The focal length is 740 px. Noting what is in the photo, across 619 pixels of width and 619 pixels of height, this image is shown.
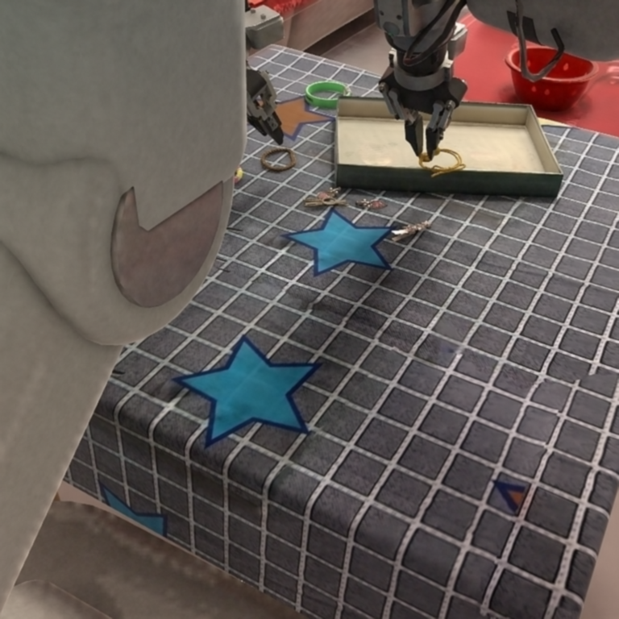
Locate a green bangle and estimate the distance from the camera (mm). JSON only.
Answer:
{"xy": [317, 87], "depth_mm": 1182}

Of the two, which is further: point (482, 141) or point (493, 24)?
point (482, 141)

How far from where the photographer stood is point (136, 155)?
0.36 m

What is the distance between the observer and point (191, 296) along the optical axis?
459 millimetres

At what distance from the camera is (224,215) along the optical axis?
0.46 metres

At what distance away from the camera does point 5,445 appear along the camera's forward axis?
1.209ft

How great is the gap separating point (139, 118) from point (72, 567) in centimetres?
65.0

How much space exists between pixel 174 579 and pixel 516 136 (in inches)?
29.86

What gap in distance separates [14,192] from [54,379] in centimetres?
9.7

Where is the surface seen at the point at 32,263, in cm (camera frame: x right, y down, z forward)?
(-13.3, -2.2, 35.9)

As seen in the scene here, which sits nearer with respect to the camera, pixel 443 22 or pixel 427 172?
pixel 443 22

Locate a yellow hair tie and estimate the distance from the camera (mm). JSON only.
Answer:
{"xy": [422, 159], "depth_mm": 884}

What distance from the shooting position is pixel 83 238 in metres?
0.35

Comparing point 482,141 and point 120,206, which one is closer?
point 120,206

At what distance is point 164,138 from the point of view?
0.37m

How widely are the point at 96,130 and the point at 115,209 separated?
0.04 metres

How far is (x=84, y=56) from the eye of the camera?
0.32 metres

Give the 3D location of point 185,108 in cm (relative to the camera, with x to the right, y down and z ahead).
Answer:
(-6.3, -10.2, 37.7)

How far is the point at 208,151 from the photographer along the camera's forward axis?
1.342ft
